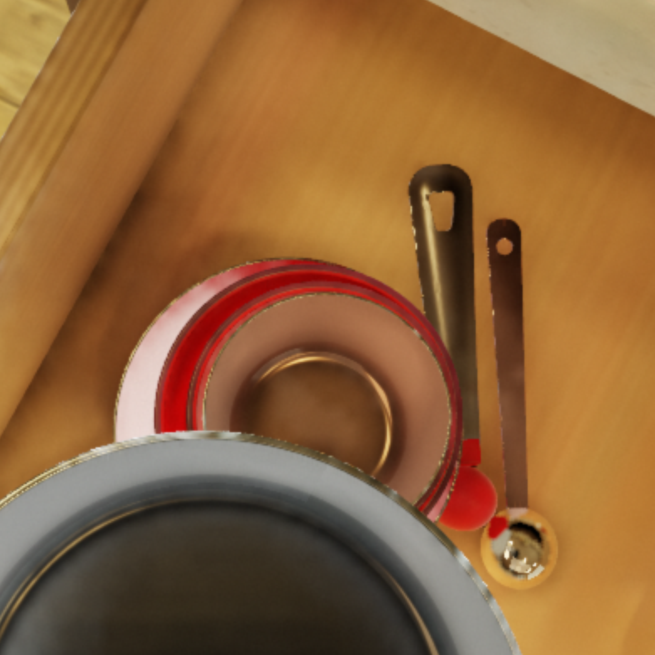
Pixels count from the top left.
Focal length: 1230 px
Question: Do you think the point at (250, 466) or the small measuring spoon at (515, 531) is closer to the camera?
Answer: The point at (250, 466) is nearer.

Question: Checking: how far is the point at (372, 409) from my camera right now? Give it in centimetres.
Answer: Its depth is about 31.7 cm.

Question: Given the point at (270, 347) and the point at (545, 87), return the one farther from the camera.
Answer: The point at (545, 87) is the farther one.

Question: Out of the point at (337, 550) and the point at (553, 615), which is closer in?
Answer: That's the point at (337, 550).

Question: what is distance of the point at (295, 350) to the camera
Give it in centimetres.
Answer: About 31.7 cm from the camera.

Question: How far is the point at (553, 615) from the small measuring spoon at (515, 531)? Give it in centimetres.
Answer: ~2.7 cm

